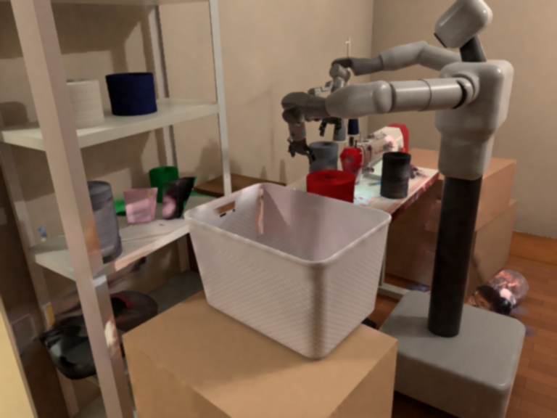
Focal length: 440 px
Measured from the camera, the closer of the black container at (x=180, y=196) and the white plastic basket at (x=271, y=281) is the white plastic basket.
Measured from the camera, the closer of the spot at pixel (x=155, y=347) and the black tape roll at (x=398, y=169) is the spot at pixel (x=155, y=347).
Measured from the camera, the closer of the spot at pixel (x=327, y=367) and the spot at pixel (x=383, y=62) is the spot at pixel (x=327, y=367).
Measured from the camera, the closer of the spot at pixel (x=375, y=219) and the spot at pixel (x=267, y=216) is the spot at pixel (x=375, y=219).
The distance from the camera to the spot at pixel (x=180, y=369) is 108 centimetres.
